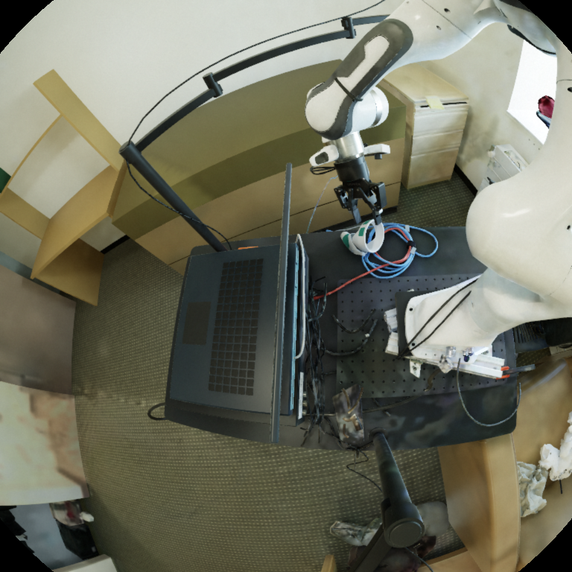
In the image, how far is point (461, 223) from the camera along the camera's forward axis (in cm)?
131.0

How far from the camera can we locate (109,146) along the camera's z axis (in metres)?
1.170

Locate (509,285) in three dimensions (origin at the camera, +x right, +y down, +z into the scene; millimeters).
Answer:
(324, -1, 267)

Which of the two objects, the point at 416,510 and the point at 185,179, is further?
the point at 185,179

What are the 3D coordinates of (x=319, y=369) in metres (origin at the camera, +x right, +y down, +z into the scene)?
(0.084, 0.207, 0.606)

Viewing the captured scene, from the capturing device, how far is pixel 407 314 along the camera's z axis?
519 mm

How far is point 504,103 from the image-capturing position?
692 millimetres

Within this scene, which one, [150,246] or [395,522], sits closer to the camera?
[395,522]

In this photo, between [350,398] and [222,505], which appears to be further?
[222,505]

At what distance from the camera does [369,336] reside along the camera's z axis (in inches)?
22.96

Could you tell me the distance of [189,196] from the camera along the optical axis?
3.395 feet

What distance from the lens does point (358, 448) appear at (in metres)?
0.496

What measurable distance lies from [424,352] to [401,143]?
987 mm

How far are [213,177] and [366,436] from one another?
106.2 cm

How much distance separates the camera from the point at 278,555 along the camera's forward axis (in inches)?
33.84

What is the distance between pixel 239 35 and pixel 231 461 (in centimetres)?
238.4

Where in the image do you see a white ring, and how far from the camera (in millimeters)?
[354,246], 645 millimeters

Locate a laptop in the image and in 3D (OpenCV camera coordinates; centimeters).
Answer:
(241,337), at (-9.9, 11.4, 55.3)

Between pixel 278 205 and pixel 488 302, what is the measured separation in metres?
1.082
